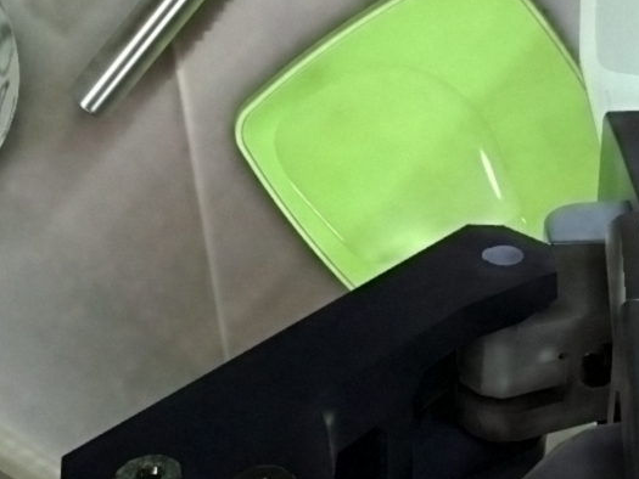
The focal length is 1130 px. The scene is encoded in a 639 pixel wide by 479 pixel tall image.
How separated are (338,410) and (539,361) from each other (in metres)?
0.030

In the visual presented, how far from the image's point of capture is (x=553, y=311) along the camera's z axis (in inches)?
4.73

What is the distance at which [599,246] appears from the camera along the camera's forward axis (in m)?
0.132

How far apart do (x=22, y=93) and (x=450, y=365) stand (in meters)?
0.271

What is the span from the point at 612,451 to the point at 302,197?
289 millimetres

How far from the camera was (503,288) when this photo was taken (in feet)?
0.376

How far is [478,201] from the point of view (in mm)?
380

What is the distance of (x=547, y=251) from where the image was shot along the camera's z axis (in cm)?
12.1

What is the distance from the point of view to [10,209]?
388 millimetres

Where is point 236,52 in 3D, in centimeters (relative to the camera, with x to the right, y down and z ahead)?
(-2.6, -6.0, 36.5)

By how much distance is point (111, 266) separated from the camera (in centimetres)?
39.8

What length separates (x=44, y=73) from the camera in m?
0.368

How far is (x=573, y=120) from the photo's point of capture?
36.8 cm

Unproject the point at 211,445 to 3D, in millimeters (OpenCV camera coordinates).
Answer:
(-9, 17, 95)

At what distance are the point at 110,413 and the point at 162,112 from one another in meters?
0.120

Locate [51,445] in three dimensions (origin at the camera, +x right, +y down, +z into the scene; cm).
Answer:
(-9.9, 7.6, 43.0)

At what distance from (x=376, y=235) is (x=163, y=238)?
0.073 meters
